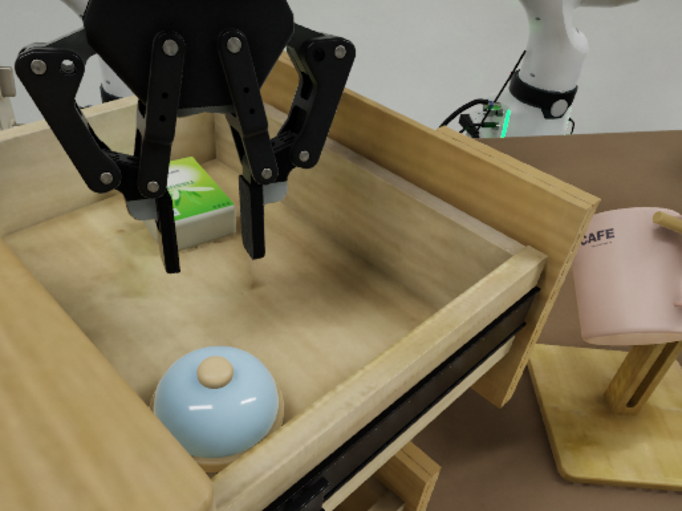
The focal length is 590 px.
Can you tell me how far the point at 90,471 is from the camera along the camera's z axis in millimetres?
131

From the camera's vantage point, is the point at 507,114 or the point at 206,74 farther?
the point at 507,114

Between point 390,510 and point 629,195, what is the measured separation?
2.374 ft

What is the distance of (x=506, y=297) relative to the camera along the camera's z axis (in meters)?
0.29

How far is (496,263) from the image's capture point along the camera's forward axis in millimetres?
322

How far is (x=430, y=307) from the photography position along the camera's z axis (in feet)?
1.21

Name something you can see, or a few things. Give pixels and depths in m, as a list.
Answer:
- pink mug (614, 291): 0.449 m
- wooden mug rack (654, 426): 0.560 m

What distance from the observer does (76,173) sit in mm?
396

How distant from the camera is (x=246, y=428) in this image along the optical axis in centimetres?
26.3

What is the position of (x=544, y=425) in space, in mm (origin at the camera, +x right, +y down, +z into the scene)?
(191, 159, 562)

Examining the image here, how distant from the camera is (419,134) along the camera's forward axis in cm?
34.0

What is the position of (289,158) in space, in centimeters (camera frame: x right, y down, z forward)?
(-2.4, -4.5, 27.4)

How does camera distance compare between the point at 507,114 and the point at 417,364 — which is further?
the point at 507,114

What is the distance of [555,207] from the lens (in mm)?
298

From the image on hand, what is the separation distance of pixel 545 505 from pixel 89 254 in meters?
0.41

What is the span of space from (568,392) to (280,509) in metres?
0.45

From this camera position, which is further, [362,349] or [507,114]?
[507,114]

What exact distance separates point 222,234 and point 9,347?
24.4 cm
